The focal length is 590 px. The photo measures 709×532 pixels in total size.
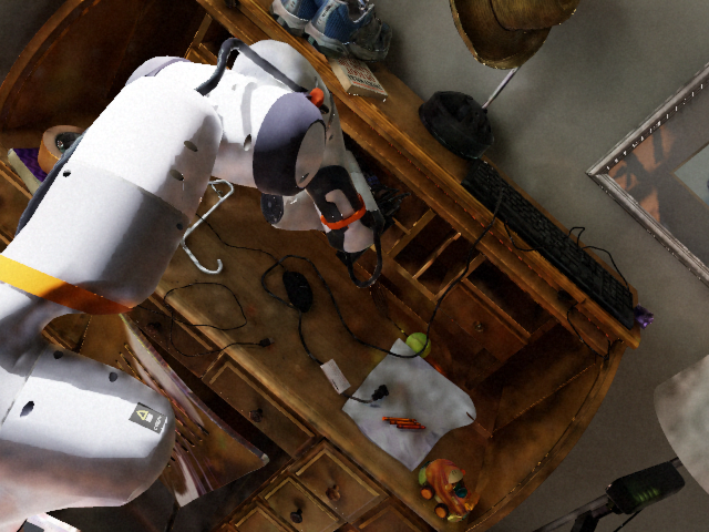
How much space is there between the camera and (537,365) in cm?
144.8

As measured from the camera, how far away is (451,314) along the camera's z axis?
1336 millimetres

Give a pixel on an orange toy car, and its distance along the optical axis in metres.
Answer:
(442, 478), 1.155 metres

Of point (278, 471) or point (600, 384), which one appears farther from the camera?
point (278, 471)

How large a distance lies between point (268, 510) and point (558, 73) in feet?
3.827

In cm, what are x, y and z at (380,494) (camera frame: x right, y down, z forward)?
(5.2, 45.5, 117.7)

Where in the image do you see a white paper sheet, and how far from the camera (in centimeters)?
[417, 381], 136.9 centimeters

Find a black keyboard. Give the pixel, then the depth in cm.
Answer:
(608, 285), 122.0 cm

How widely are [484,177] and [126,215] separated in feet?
2.822

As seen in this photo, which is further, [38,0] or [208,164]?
[38,0]

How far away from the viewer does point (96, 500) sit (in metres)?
0.481

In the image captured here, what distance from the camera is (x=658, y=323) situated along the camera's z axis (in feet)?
4.674

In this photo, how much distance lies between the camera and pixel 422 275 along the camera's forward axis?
4.522 ft

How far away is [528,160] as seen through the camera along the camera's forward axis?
4.487 ft

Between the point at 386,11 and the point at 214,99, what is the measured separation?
2.934 ft

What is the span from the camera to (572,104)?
4.199 ft

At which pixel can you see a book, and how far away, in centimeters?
[368, 84], 118.0 centimeters

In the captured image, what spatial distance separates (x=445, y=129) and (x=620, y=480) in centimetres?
75.9

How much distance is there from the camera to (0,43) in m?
1.099

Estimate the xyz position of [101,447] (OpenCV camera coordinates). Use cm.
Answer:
(-19.2, 13.8, 46.1)

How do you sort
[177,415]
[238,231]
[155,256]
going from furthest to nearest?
1. [238,231]
2. [177,415]
3. [155,256]

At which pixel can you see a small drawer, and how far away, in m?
(504,344), 1.320 m
